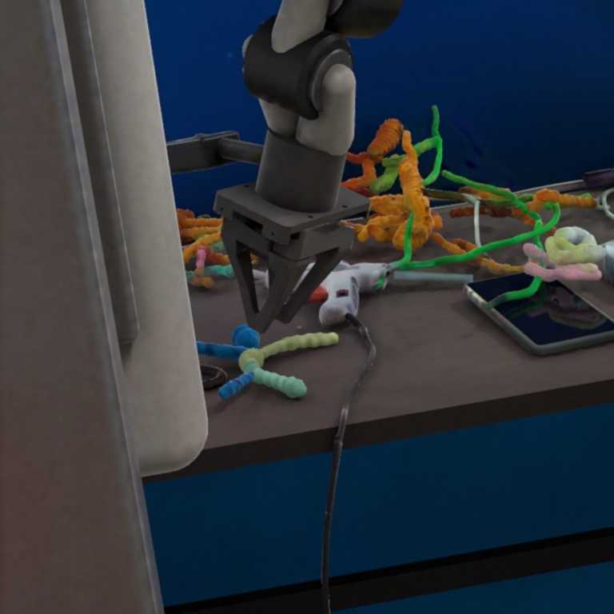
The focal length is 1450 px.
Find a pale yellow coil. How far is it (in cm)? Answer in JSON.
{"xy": [560, 244], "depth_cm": 116.4}
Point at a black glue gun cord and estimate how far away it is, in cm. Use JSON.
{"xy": [344, 417], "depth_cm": 98.1}
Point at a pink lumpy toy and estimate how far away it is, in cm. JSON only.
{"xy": [570, 272], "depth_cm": 114.5}
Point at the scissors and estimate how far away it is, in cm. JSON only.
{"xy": [214, 372], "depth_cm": 110.2}
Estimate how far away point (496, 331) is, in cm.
113.0
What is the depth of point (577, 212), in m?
1.419
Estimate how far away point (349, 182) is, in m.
1.402
